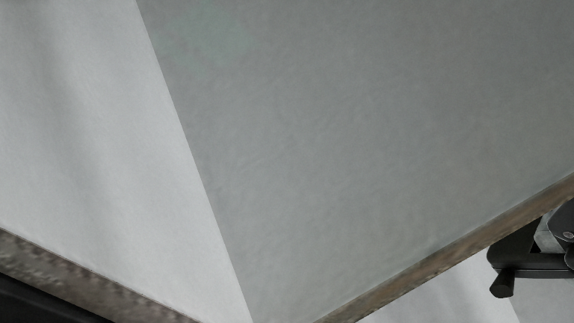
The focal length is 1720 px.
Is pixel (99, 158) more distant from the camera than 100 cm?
no
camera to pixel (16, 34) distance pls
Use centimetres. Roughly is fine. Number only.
45
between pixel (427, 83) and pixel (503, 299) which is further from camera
pixel (503, 299)
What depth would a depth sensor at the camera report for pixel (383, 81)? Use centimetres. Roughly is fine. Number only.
49
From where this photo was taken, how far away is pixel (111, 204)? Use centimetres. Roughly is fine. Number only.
44
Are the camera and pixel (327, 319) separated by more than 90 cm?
no
